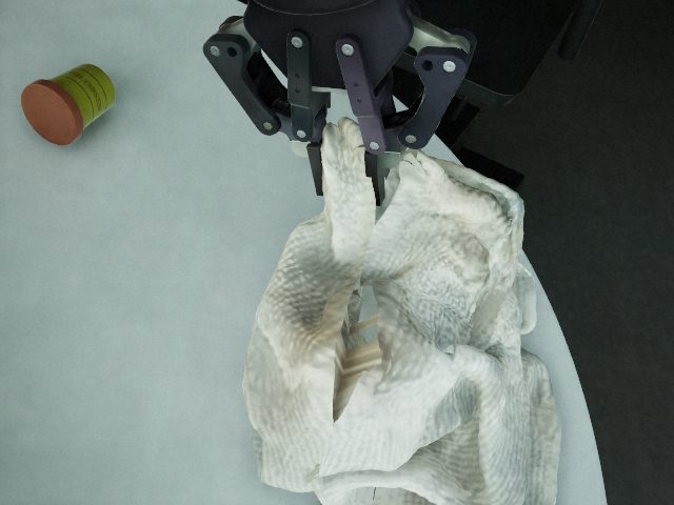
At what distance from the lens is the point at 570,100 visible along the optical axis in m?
2.01

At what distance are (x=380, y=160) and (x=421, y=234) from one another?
0.05m

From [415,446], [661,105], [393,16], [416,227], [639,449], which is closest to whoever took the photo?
[393,16]

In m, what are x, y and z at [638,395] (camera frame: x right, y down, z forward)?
(0.598, 0.283, 1.376)

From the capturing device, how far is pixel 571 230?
5.428 ft

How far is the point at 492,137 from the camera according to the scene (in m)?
1.84

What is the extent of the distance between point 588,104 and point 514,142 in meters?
0.34

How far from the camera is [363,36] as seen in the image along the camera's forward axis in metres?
0.32

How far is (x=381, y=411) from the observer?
1.112 feet

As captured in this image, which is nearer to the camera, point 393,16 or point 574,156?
point 393,16

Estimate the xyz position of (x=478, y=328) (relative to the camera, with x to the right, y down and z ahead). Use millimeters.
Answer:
(85, 46, 416)

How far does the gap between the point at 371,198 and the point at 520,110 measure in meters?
1.68

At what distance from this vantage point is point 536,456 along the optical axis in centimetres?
40.6

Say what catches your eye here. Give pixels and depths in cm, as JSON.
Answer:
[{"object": "white towel", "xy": [466, 360], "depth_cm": 35.3}, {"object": "green tub", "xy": [90, 93], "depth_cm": 52.2}]

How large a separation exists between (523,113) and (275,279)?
1.71m

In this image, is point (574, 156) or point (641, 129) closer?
point (574, 156)

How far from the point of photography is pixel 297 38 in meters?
0.32

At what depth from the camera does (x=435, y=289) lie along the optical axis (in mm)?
385
